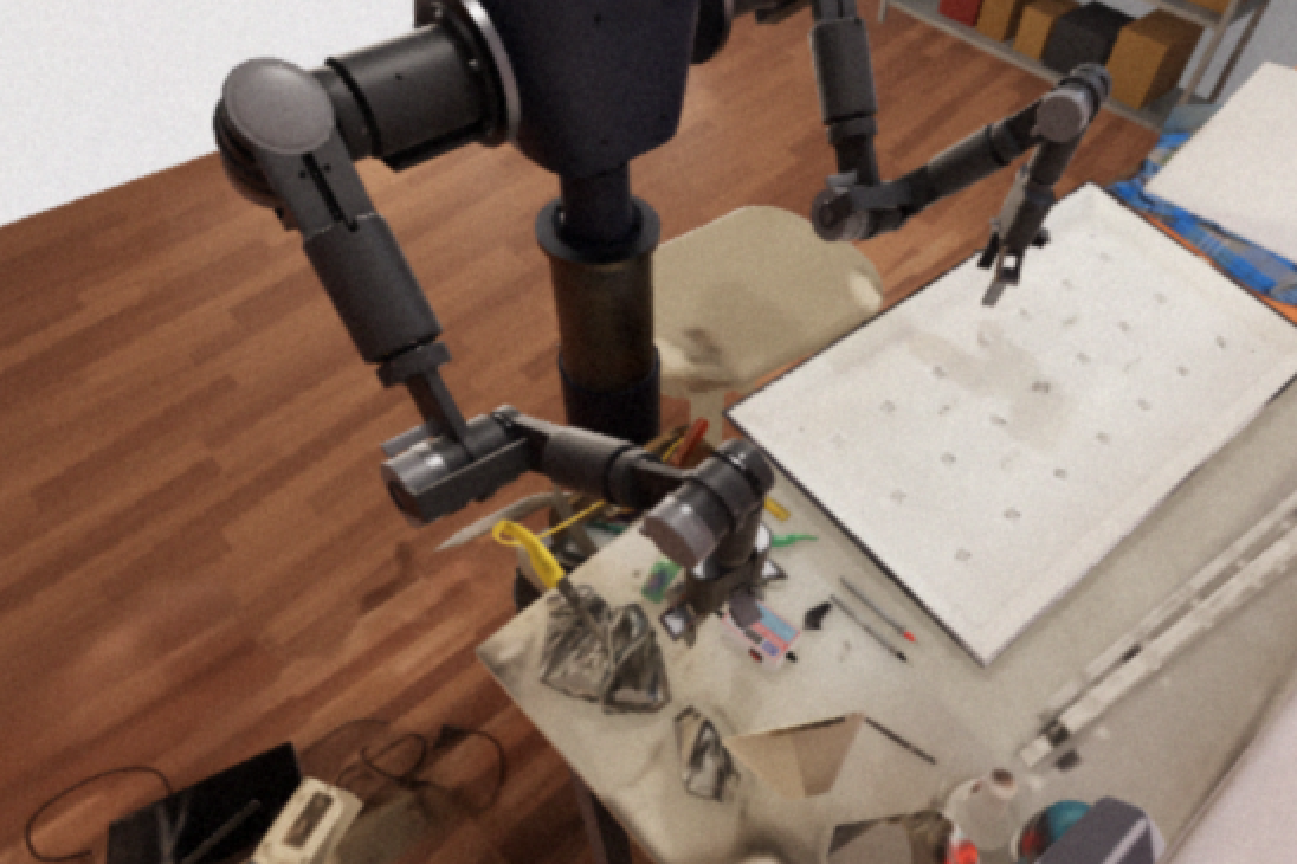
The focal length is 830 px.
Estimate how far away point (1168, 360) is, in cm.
140.3
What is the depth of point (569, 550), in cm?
133.0
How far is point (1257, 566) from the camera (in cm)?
118.6
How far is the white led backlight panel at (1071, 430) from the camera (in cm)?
136.5
